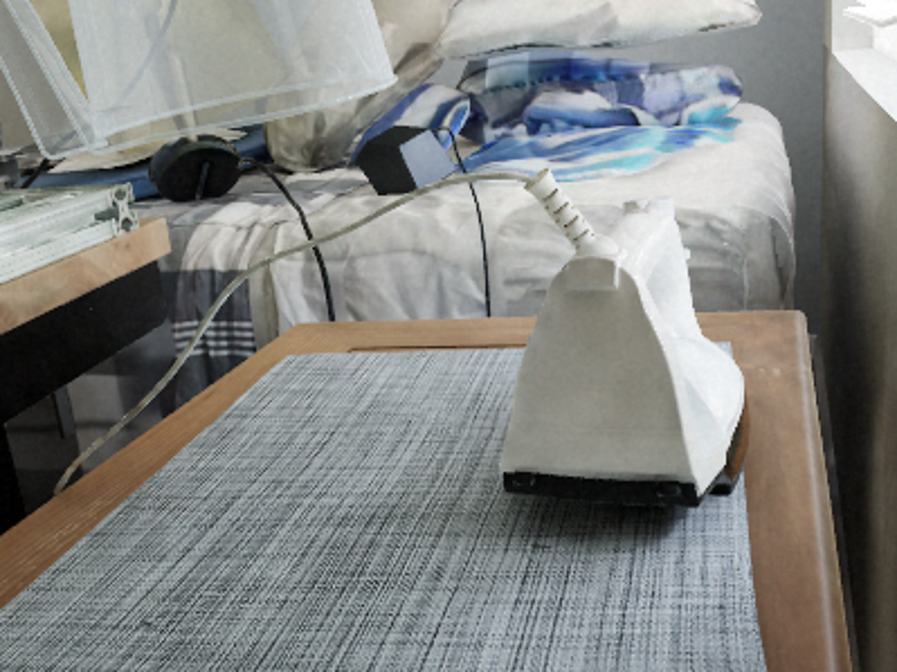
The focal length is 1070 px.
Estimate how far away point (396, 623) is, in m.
0.440
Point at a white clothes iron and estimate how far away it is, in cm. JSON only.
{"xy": [671, 428], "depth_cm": 46.5}
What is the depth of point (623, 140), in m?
1.510
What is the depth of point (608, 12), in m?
1.442
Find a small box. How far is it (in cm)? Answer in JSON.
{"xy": [392, 167], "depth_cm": 134.5}
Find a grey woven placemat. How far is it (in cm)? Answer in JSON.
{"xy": [488, 607], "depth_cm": 44.4}
